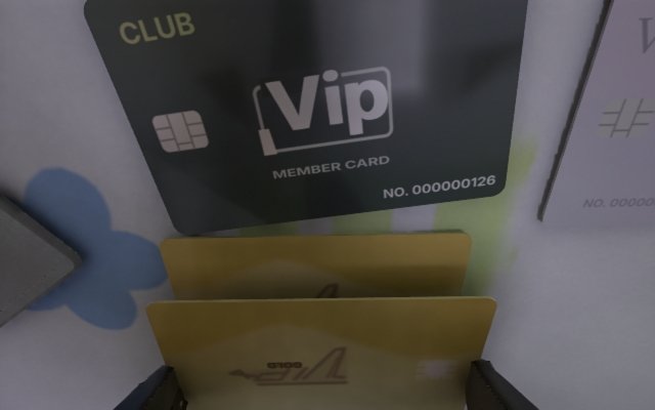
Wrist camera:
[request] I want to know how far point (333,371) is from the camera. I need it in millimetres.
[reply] 90 millimeters.
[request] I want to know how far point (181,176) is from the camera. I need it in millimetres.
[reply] 79 millimeters.
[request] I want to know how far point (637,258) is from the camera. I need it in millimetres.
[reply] 93 millimeters.
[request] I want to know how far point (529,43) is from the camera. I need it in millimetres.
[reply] 68 millimeters.
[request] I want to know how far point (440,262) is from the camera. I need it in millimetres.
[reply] 91 millimeters.
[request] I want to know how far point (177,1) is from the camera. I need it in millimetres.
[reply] 62 millimeters.
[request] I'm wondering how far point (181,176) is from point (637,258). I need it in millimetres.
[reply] 128 millimeters.
